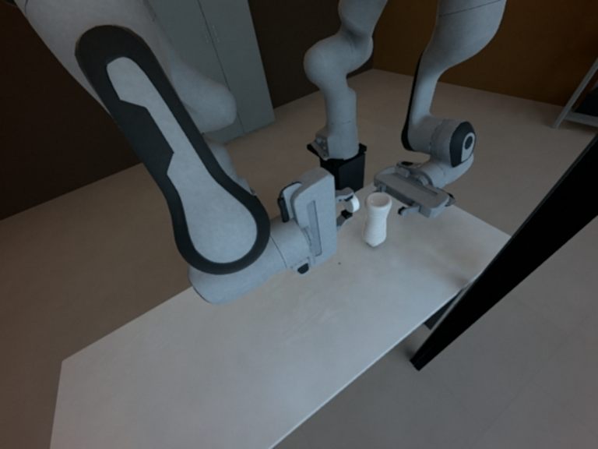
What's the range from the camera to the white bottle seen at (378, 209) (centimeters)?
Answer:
55.5 cm
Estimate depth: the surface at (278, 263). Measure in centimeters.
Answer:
35.3 cm
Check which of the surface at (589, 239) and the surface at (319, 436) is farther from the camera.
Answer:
the surface at (589, 239)
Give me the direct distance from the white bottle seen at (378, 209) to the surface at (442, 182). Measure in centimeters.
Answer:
20.9 cm
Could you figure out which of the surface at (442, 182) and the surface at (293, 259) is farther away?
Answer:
the surface at (442, 182)
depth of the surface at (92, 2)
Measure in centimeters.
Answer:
20.9 cm
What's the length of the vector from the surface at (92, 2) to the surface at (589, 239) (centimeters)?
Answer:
218.7 cm
